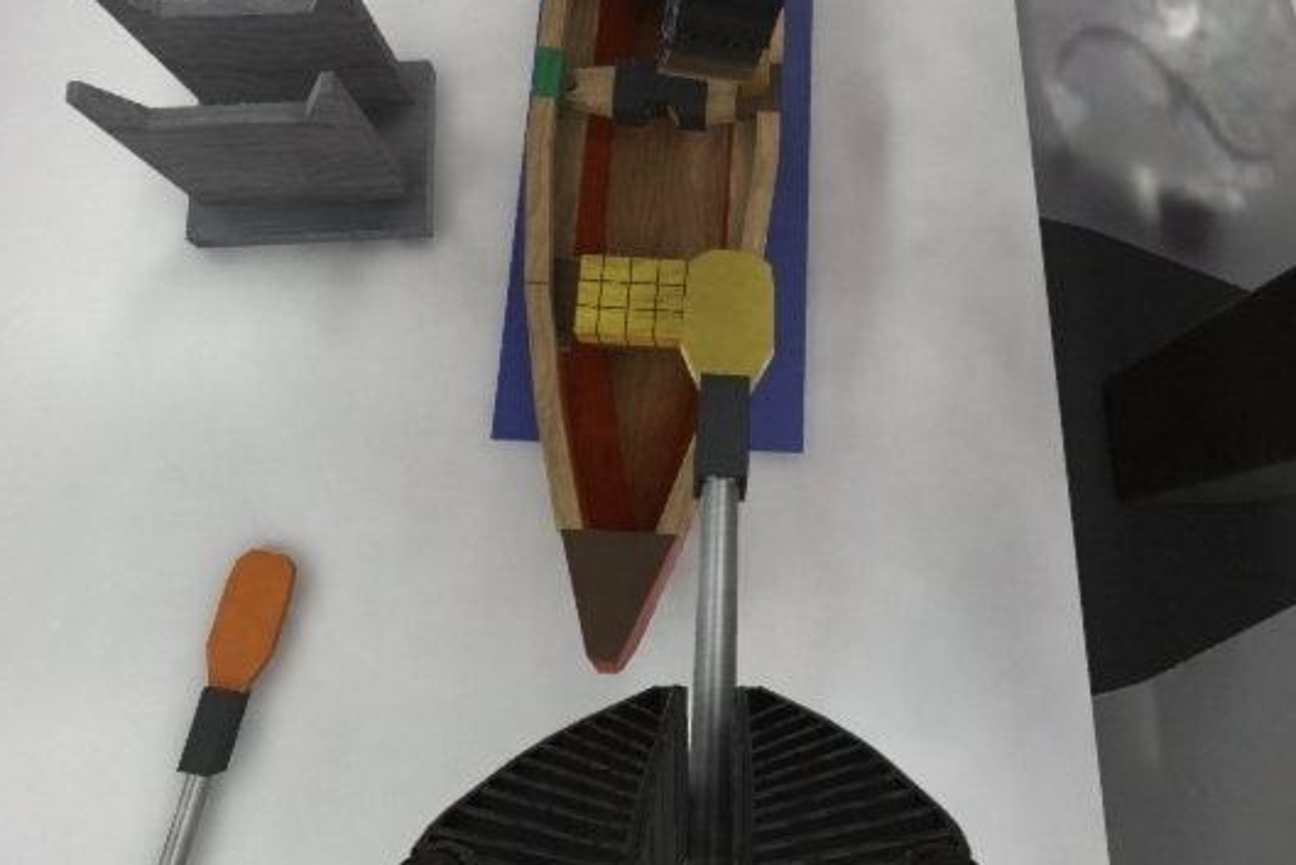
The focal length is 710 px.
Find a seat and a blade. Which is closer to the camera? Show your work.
Seat: pixel (652, 285), depth ≈ 25.6 cm
Blade: pixel (736, 300), depth ≈ 19.1 cm
Compare the depths: 19.1 < 25.6
Answer: blade
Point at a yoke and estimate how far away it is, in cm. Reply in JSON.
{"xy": [694, 101], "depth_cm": 27.2}
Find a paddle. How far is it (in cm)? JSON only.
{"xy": [265, 606], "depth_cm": 27.3}
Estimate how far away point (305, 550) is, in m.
0.286
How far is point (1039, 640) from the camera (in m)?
0.290
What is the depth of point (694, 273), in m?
0.196
